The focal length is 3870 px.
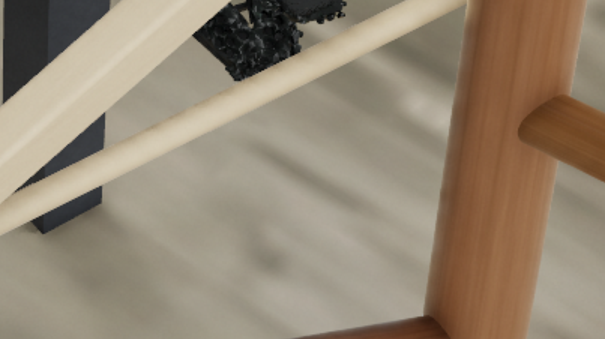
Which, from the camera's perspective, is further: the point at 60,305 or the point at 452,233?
the point at 60,305

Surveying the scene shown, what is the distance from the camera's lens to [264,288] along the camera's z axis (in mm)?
2236

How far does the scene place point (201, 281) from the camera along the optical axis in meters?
2.24

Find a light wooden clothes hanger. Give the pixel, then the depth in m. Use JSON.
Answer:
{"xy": [83, 86], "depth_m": 1.010}

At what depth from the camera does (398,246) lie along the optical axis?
7.422 ft

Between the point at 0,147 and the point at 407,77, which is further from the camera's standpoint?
the point at 407,77

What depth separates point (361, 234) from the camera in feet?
7.43

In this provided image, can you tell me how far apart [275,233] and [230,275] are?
0.137ft

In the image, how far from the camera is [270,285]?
223.7 centimetres

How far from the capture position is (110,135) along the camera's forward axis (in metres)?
2.30

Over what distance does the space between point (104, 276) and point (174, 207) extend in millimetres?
67

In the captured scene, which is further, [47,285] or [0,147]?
[47,285]

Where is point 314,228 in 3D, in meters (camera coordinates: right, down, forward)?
(0.007, 0.035, 2.267)

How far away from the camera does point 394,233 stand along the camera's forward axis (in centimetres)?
226.9

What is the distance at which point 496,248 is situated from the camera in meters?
1.13

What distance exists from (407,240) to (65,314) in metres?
0.21

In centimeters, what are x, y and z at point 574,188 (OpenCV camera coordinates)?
(16.2, 1.1, 230.0)

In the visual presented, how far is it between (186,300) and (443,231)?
43.18 inches
